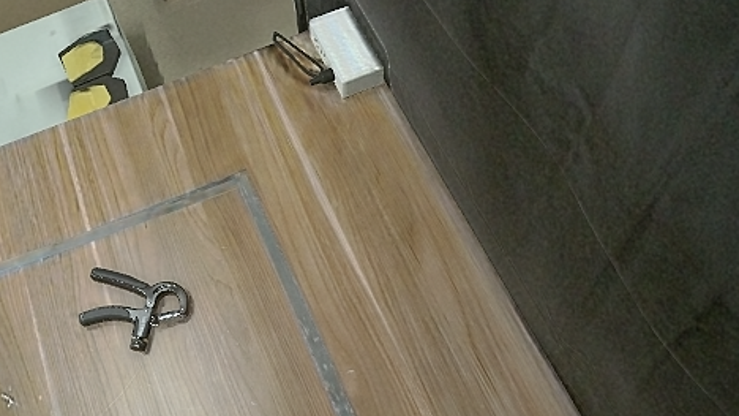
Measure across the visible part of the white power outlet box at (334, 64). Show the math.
True size ≈ 14.3 cm
Opposite edges: (309, 21), (352, 94)
Size in pixels = √((352 - 309)² + (94 - 21)²) = 85 px
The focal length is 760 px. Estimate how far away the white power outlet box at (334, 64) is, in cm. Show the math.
Distance = focal length · true size / size in pixels = 760 · 14.3 / 85 = 127.9 cm
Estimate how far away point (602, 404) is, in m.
0.898
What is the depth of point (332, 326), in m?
1.036
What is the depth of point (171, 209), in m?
1.152
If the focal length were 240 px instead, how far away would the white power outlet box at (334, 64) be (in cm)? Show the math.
Distance = focal length · true size / size in pixels = 240 · 14.3 / 85 = 40.4 cm
